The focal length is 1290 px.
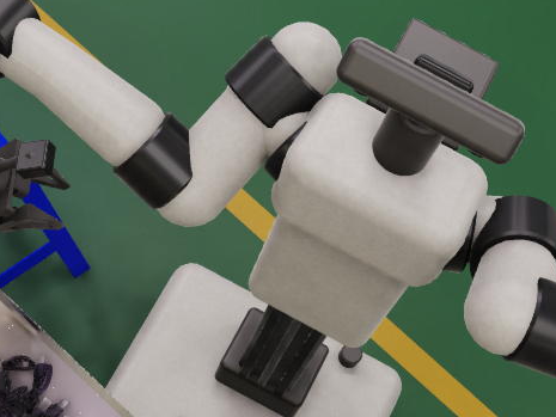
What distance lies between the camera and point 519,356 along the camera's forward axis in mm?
1221

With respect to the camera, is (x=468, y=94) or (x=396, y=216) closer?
(x=468, y=94)

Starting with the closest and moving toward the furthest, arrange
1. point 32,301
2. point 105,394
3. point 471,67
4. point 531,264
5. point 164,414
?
point 531,264, point 471,67, point 105,394, point 164,414, point 32,301

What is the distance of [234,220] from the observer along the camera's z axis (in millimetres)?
2635

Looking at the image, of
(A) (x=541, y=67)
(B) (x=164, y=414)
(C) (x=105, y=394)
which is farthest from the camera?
(A) (x=541, y=67)

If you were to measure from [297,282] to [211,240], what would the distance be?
108.0 centimetres

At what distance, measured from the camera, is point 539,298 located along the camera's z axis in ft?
3.975

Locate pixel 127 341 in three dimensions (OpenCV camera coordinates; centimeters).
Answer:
(-29.1, 25.6, 248.2)

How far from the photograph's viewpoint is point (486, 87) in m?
1.397

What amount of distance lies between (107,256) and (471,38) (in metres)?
0.997

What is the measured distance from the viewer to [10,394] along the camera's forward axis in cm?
162.5

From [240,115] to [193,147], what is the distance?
0.202ft

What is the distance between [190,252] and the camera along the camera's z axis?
258.6 centimetres

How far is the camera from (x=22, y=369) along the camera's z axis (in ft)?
5.383

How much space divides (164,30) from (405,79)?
1.697 metres

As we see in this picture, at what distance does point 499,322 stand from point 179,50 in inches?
66.57

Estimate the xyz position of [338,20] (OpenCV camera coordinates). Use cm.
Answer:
(13.7, -42.0, 289.5)

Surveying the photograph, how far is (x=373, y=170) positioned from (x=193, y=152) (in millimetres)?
192

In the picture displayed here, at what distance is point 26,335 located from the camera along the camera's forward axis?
1667 mm

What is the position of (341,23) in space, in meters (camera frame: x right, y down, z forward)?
(0.142, -0.415, 2.894)

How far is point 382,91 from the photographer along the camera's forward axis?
46.00 inches

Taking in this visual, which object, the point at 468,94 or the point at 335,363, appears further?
the point at 335,363

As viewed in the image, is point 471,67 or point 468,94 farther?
point 471,67
